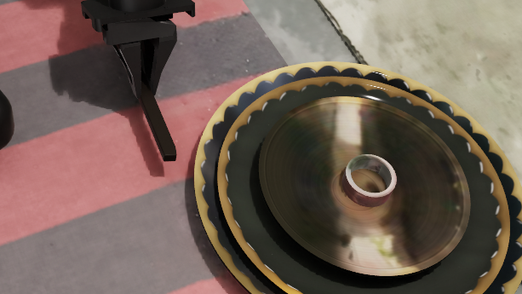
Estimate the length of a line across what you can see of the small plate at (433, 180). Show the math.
Physical span ≈ 21.5 cm
Opposite edges: (265, 138), (462, 236)
Span in pixels = √((462 - 265)² + (236 - 138)²) = 220 px
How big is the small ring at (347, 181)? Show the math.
Physical span ≈ 5.2 cm
Opposite edges: (345, 169), (392, 192)
Span in pixels = √((392 - 345)² + (192 - 169)²) = 52 px
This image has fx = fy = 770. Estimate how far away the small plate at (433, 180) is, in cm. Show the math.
Distance from the camera = focal length · physical span / span in pixels = 770 · 21.5 / 220 = 75.2 cm
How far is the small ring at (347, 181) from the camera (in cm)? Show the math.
Distance from the camera = focal length · physical span / span in pixels = 770 · 5.2 / 52 = 77.0 cm
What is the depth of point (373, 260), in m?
0.727
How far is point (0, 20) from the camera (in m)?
0.915
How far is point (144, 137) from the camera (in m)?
0.831
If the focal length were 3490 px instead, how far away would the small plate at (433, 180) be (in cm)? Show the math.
Distance from the camera = focal length · physical span / span in pixels = 3490 · 21.5 / 220 = 341.1 cm
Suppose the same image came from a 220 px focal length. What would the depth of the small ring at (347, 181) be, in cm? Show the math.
Distance from the camera = focal length · physical span / span in pixels = 220 · 5.2 / 52 = 22.0 cm
